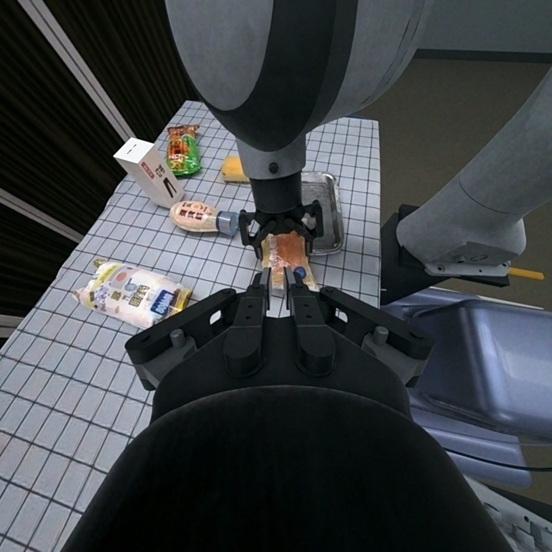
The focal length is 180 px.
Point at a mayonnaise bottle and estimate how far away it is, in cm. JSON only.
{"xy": [200, 221], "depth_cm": 39.6}
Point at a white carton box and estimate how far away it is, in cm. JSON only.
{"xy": [160, 180], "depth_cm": 40.3}
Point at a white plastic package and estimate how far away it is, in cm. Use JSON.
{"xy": [121, 292], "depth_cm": 31.6}
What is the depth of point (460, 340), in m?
0.333
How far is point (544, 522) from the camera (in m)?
0.229
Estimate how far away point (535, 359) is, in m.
0.288
